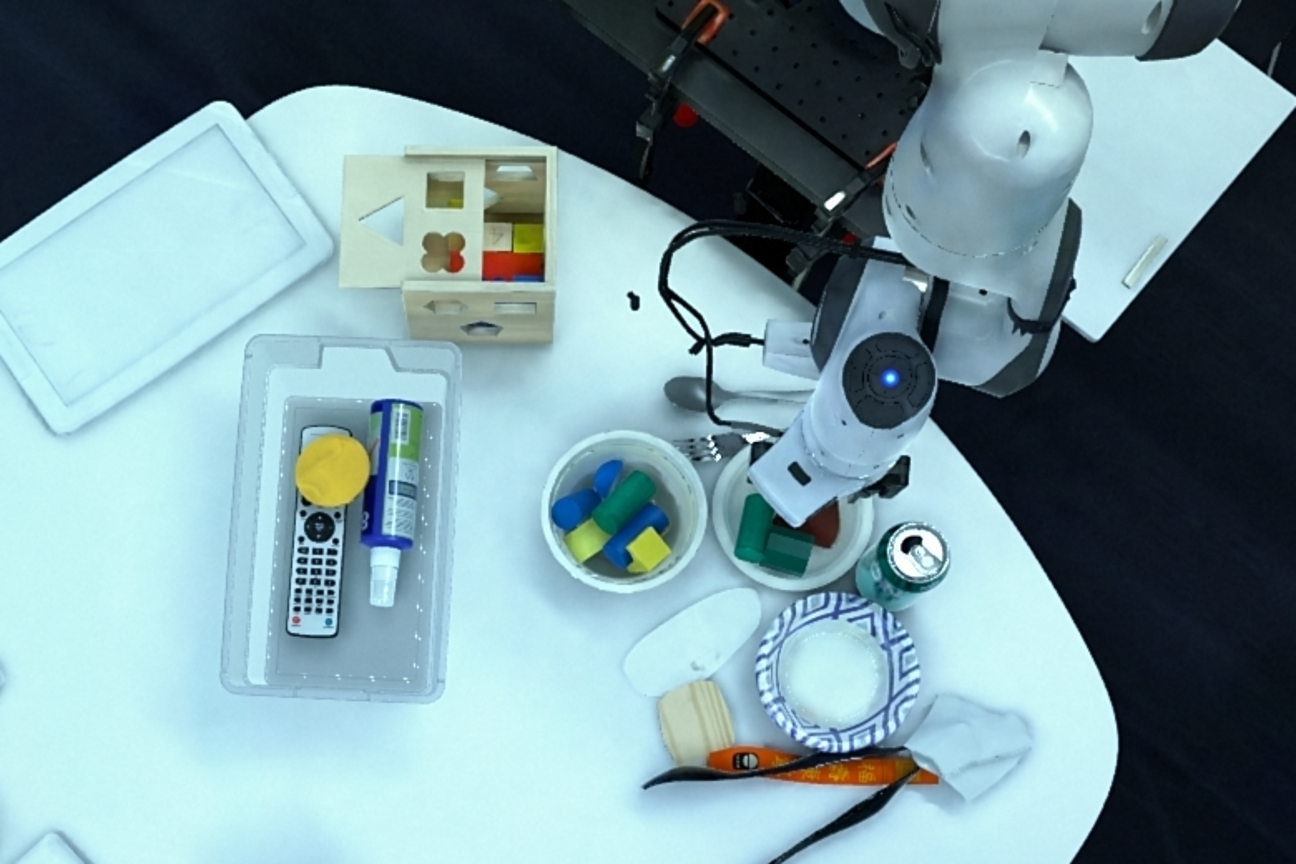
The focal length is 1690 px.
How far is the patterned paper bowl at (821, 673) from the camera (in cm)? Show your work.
True size ≈ 15.0 cm
Edge pixels: (779, 614), (895, 730)
Size in the image = √((895 − 779)² + (730 − 614)²) = 164 px
Depth = focal length × true size / size in the image = 1690 × 15.0 / 164 = 154.6 cm
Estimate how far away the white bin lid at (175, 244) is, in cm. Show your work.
True size ≈ 33.6 cm
Edge pixels: (3, 364), (282, 170)
Size in the image = √((282 − 3)² + (364 − 170)²) = 340 px
Depth = focal length × true size / size in the image = 1690 × 33.6 / 340 = 167.0 cm
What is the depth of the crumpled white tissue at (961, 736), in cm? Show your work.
True size ≈ 8.7 cm
Edge pixels: (930, 713), (1007, 770)
Size in the image = √((1007 − 930)² + (770 − 713)²) = 96 px
Depth = focal length × true size / size in the image = 1690 × 8.7 / 96 = 153.2 cm
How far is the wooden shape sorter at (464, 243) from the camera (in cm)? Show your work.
True size ≈ 19.6 cm
Edge pixels: (340, 242), (556, 245)
Size in the image = √((556 − 340)² + (245 − 242)²) = 216 px
Depth = focal length × true size / size in the image = 1690 × 19.6 / 216 = 153.4 cm
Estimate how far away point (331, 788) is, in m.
1.596
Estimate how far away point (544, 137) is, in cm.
249.3
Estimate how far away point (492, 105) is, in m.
2.503
